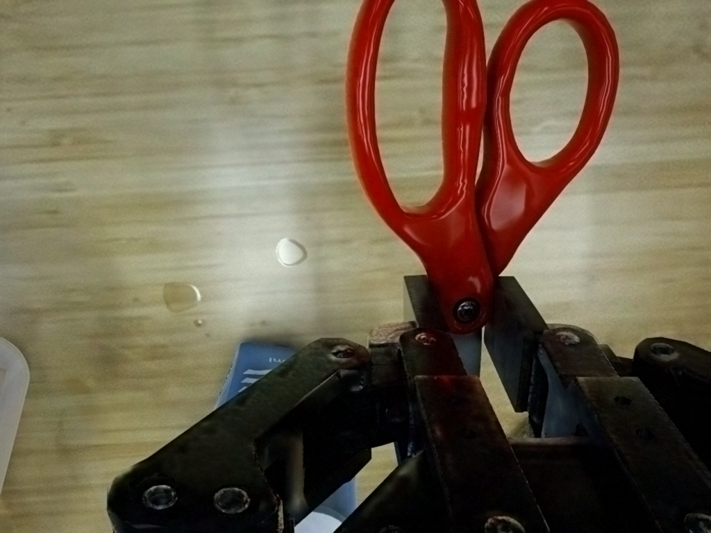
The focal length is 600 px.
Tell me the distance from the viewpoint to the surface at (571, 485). 9.0 centimeters
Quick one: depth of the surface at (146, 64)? 25.3 centimeters
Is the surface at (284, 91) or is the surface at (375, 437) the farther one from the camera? The surface at (284, 91)
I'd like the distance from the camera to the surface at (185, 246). 27.8 centimeters
